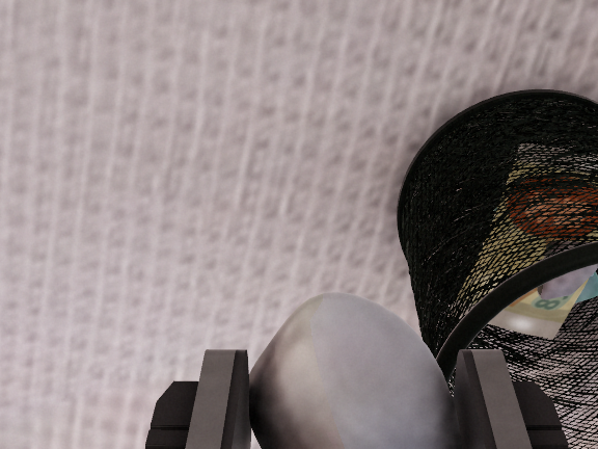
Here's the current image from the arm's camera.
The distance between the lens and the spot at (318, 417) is 131 mm.
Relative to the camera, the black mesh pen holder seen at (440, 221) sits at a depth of 234 mm.
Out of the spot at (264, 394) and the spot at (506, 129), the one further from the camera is the spot at (506, 129).
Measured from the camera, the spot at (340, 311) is 142 mm away.
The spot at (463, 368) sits 139 mm from the camera.
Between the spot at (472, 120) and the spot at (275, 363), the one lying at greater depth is the spot at (472, 120).
